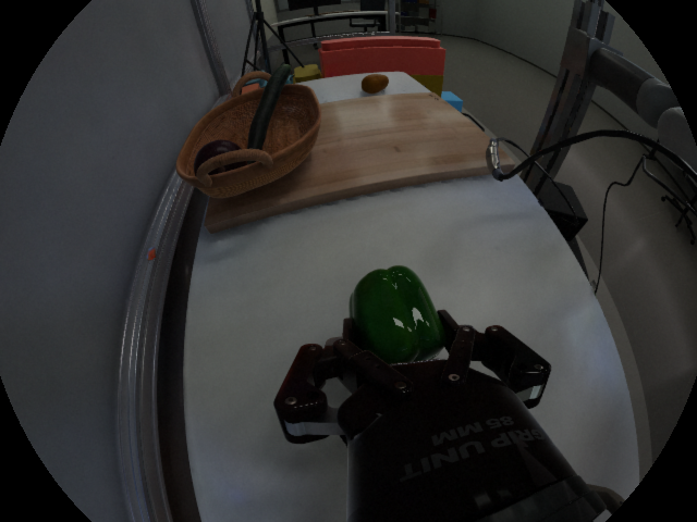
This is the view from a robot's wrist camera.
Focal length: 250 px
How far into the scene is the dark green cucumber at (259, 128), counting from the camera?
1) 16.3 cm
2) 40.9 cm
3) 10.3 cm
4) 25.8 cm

2

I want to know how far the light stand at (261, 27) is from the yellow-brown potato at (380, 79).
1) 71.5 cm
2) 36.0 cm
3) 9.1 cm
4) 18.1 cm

1

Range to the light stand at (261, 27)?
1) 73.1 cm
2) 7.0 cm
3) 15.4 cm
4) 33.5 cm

1

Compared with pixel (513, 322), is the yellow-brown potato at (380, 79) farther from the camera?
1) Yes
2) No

1

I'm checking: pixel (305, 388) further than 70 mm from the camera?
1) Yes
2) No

1

